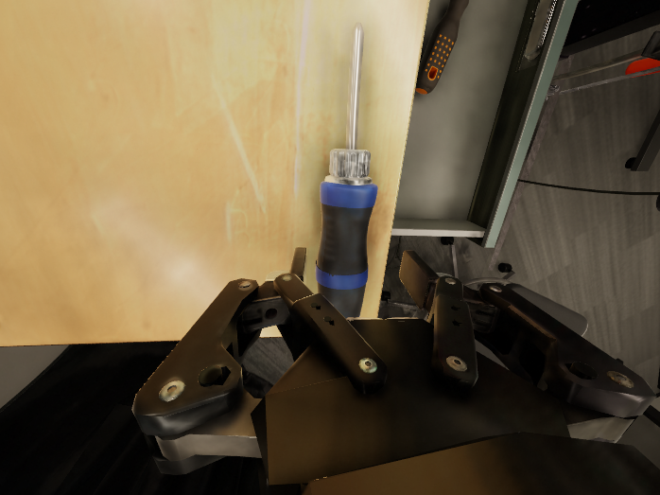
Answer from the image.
Which is the more distant of the orange black dotted screwdriver at (426,66) and point (139,168)? Answer: orange black dotted screwdriver at (426,66)
Which is the more distant of point (338,145) and point (499,193)? Answer: point (499,193)
Which is the more distant of point (393,332) and point (613,123)? Answer: point (613,123)
